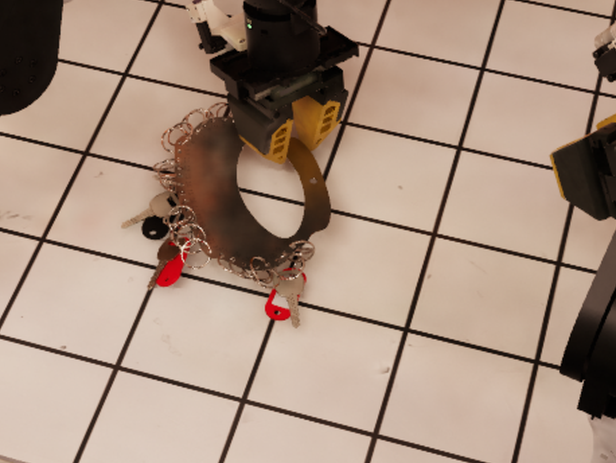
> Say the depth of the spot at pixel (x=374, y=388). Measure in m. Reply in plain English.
That's 1.18 meters.
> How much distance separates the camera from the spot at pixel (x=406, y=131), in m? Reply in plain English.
That's 1.35 meters.
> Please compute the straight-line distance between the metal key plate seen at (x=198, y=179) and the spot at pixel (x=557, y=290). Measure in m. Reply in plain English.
Straight line: 0.30 meters.
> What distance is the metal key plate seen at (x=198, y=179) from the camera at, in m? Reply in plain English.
1.26 meters or so.
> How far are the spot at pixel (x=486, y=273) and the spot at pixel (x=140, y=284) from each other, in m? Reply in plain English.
Straight line: 0.27 meters.
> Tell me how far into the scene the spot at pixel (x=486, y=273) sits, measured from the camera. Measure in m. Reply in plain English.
Looks like 1.25 meters.
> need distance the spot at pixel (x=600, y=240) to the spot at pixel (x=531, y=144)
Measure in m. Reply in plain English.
Best guess: 0.11 meters.
